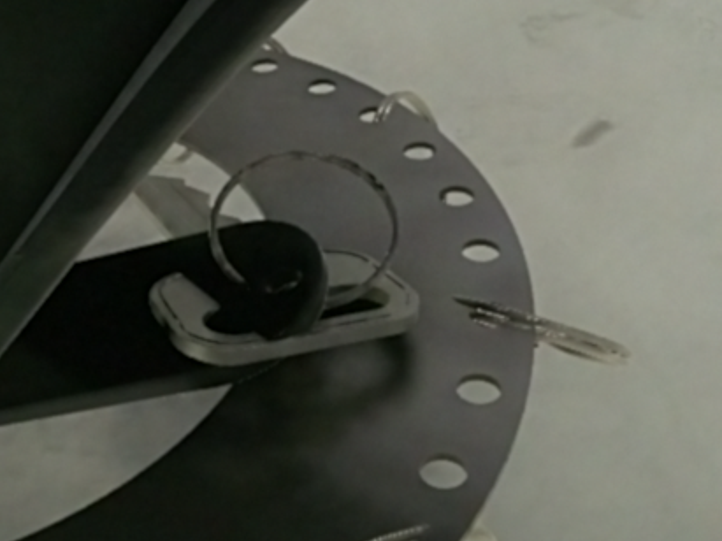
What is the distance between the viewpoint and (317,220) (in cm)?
13.3

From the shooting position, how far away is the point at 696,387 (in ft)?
0.633

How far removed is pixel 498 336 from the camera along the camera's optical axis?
115mm

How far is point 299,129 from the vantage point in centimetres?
15.0

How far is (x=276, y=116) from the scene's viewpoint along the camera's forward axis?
15.3cm

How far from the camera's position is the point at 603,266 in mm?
212

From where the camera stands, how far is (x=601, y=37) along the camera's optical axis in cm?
26.8

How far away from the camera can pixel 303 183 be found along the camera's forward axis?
0.457 ft

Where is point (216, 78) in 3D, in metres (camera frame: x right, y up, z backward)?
(-0.008, 0.010, -0.059)

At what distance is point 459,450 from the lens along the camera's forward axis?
0.336ft
